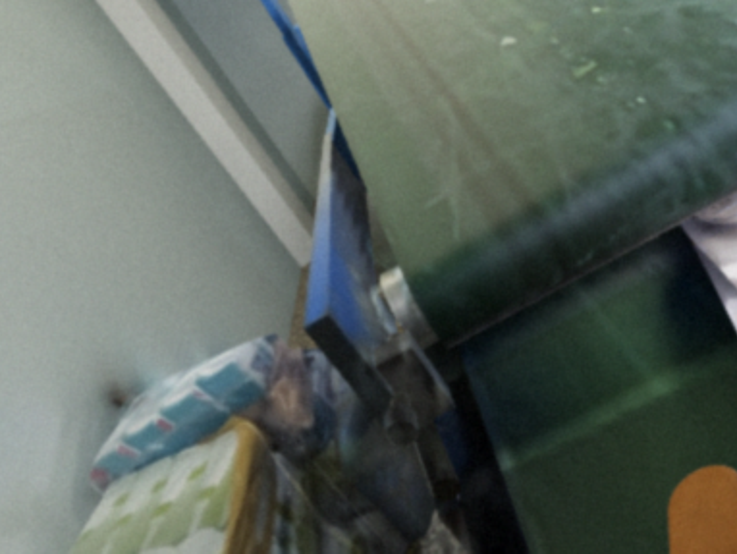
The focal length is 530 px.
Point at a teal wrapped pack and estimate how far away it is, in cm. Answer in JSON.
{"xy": [197, 394], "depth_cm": 96.6}
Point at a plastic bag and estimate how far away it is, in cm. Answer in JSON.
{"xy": [311, 412], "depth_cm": 102.7}
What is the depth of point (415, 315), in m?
0.263
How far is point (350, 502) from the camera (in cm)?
104.6
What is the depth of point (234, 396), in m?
0.944
